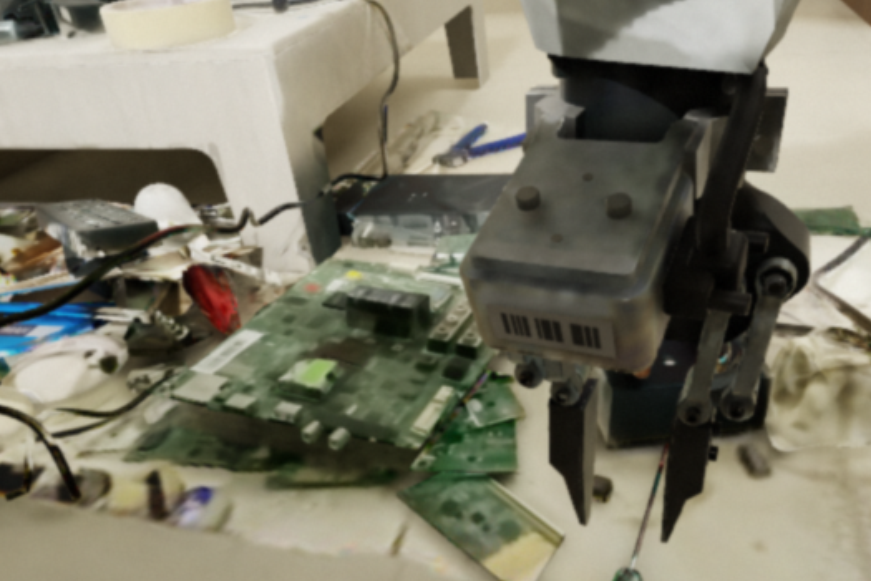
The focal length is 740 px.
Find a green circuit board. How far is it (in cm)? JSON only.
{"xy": [334, 331], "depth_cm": 44.6}
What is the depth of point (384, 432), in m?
0.360
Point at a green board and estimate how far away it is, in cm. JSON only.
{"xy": [513, 543], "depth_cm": 32.5}
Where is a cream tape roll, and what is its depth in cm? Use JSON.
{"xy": [176, 12], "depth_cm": 50.0}
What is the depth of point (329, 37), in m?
0.583
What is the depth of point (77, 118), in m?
0.552
